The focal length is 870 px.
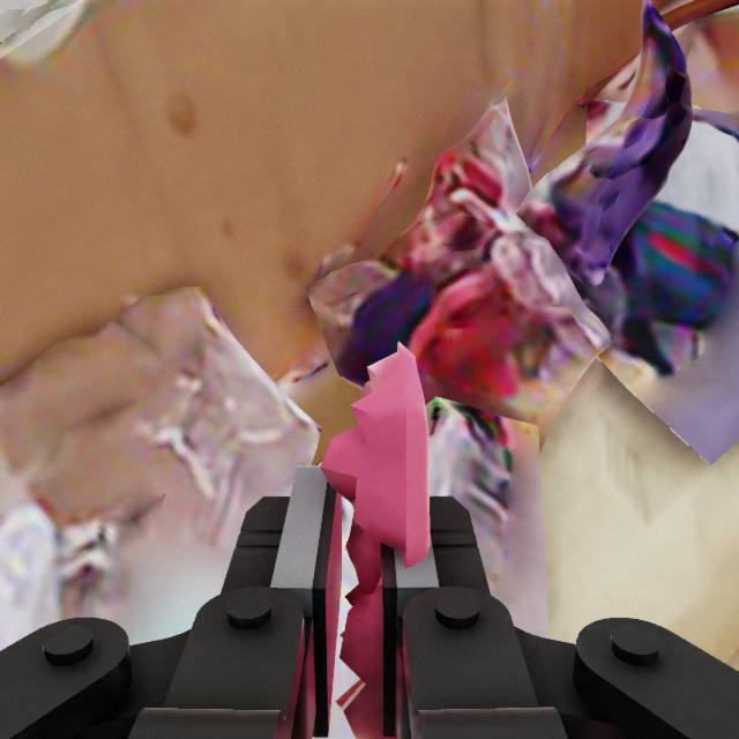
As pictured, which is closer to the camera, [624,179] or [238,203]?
[238,203]

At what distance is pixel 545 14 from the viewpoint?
45.3 cm

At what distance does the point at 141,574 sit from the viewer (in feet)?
1.052

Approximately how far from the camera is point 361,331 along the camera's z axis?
427 millimetres

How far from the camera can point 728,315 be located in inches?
16.79

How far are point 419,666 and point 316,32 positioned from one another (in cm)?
29.3

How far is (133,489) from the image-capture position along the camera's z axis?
0.332 meters

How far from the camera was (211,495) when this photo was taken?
0.357m

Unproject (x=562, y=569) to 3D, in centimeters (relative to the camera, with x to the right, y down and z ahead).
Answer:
(8.9, 9.2, 40.1)

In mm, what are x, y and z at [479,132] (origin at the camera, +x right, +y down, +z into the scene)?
(55, -119, 437)

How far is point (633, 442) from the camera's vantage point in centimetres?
44.3

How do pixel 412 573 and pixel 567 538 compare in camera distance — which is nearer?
pixel 412 573

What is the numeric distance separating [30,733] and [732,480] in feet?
1.330

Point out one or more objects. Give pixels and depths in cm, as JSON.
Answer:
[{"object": "pink scrap", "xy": [385, 479], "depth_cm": 11.1}]

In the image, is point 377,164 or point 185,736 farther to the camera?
point 377,164

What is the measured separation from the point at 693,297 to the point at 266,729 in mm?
400

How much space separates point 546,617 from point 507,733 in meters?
0.303

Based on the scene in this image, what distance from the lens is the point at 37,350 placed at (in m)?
0.314
